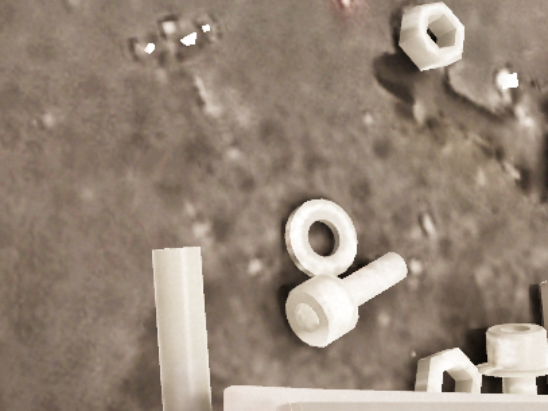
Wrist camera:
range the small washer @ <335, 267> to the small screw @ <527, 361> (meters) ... 0.034
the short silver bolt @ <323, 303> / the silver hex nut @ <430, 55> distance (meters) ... 0.052
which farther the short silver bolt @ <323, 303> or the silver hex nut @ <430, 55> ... silver hex nut
